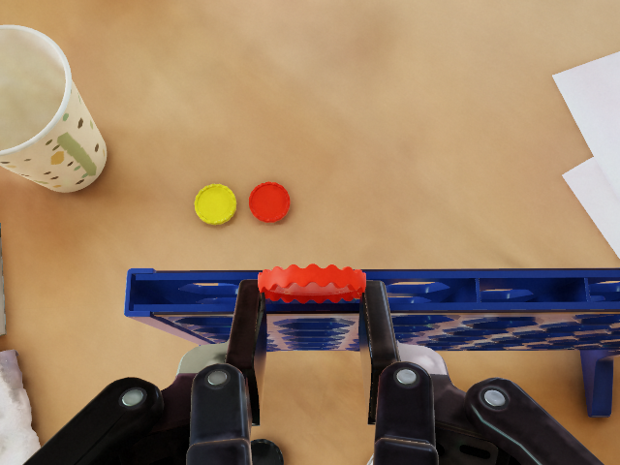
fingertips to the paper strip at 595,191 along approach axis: 263 millimetres
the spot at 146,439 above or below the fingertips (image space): below
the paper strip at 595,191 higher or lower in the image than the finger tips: higher
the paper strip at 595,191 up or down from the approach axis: down
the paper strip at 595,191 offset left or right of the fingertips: 221 millimetres to the right
